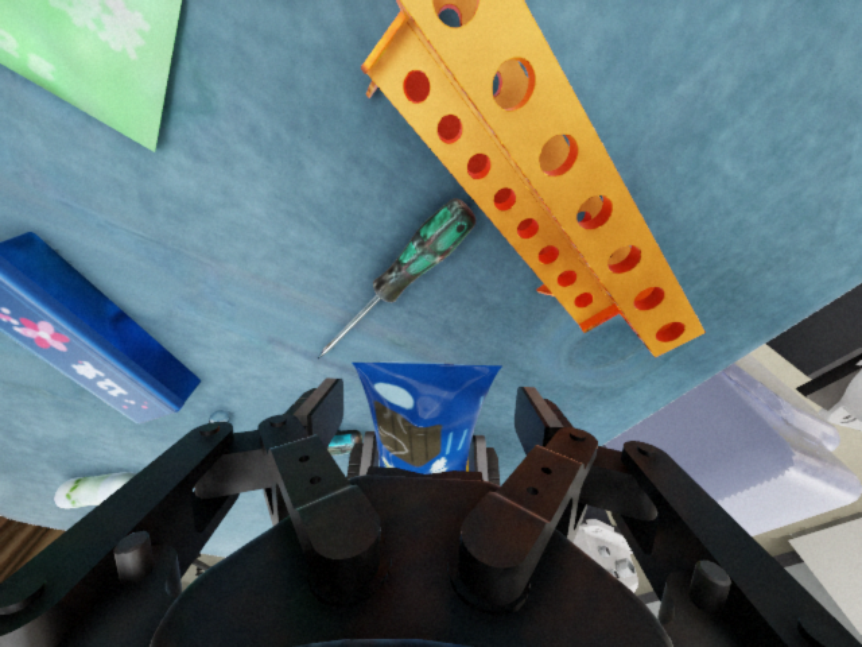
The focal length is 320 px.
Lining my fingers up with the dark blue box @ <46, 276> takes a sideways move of 27.1 cm left.
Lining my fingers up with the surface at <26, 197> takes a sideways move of 26.7 cm left.
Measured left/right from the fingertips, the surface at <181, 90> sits 13.7 cm left.
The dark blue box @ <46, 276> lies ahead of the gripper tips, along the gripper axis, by 7.7 cm.
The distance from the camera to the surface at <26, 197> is 20.7 cm.
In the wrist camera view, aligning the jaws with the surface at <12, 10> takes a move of 19.7 cm left and 18.0 cm up.
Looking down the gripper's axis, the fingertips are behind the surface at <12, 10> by 3.2 cm.
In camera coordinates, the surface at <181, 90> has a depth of 17.3 cm.
